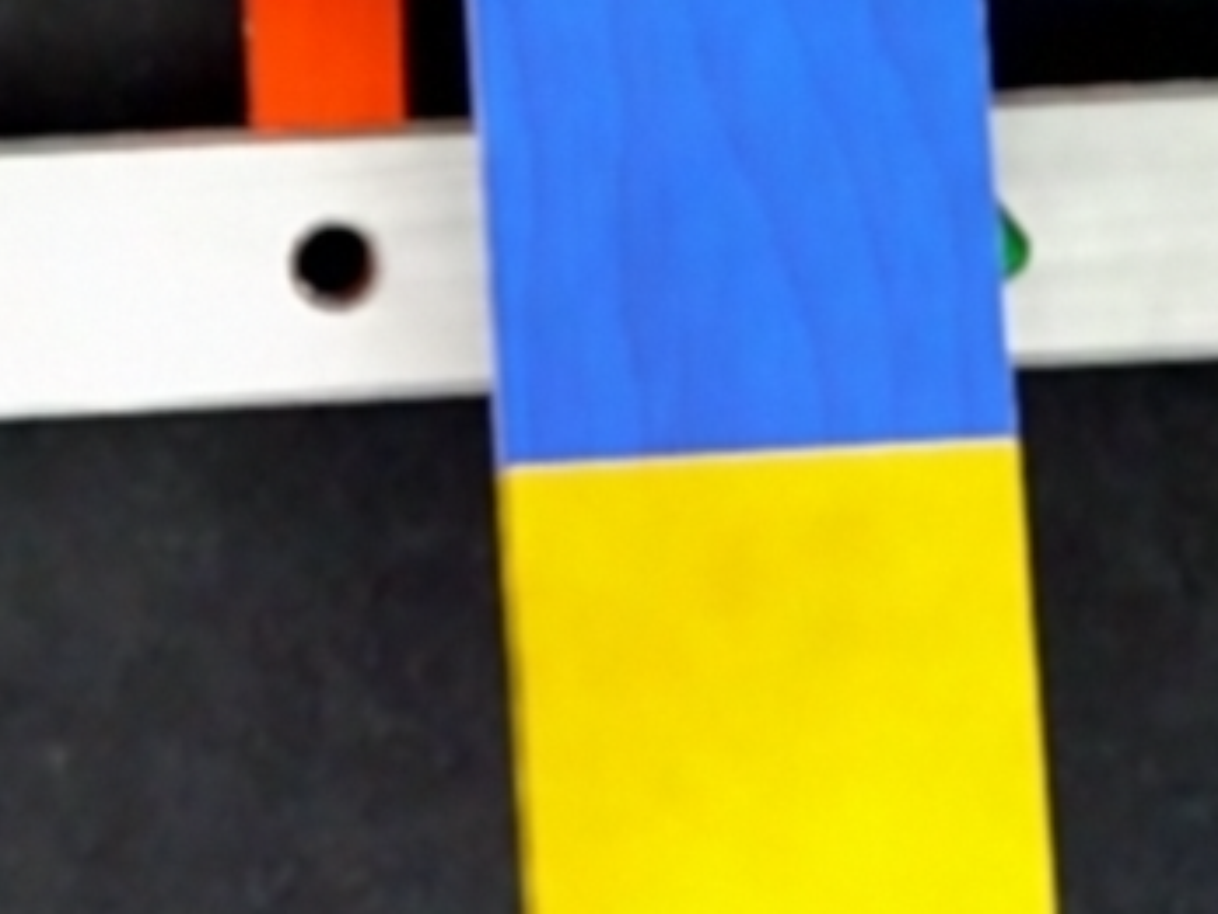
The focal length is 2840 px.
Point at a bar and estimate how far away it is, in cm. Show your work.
Position in the image: (85, 229)
Edge pixels: (181, 133), (194, 405)
Span in the image = sqrt((194 - 181)**2 + (405 - 133)**2) = 272 px
Physical span ~ 1.8 cm
Distance from the camera = focal length * physical span / span in the image = 2840 * 1.8 / 272 = 18.8 cm
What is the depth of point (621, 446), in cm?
14.4
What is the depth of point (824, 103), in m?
0.14
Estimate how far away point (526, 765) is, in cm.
14.3
